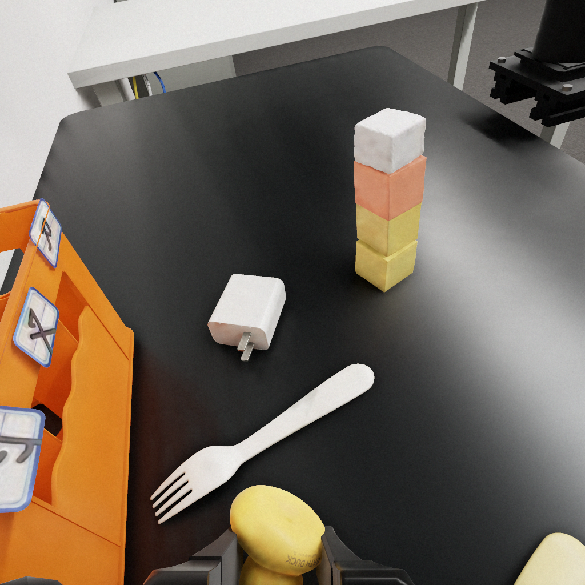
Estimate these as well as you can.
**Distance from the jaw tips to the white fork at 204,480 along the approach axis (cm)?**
Something like 4.1 cm.

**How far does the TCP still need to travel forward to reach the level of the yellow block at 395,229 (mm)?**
I'd say 88 mm.

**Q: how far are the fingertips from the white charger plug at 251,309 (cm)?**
About 15.2 cm from the white charger plug at 251,309.

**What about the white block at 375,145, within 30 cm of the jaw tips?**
Yes

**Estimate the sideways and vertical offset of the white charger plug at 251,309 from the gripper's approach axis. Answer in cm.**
The alignment correction needed for the white charger plug at 251,309 in the tool frame is 2.6 cm to the left and 11.8 cm up.

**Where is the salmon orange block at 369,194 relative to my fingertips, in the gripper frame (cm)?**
The fingertips will meet the salmon orange block at 369,194 after a gripper-frame move of 5.8 cm to the right, 19.8 cm up and 7.6 cm forward.

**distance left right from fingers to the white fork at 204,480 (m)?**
Approximately 0.046 m to the left.

